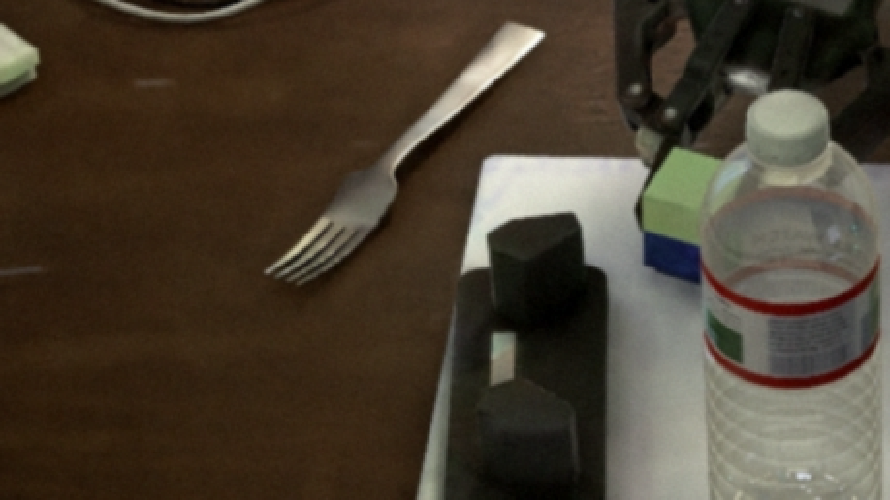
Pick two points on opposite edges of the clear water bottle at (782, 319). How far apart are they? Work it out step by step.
True size ≈ 6.2 cm
Endpoints: (704, 321), (880, 318)
Apparent size = √((880 − 704)² + (321 − 318)²) = 176 px
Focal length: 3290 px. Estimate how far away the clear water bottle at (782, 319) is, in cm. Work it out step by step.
Depth = focal length × true size ÷ apparent size = 3290 × 6.2 ÷ 176 = 115.9 cm
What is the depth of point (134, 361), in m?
1.33
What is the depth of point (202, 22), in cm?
150.5
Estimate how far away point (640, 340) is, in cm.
131.4
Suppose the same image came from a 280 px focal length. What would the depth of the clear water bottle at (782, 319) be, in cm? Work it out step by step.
Depth = focal length × true size ÷ apparent size = 280 × 6.2 ÷ 176 = 9.9 cm
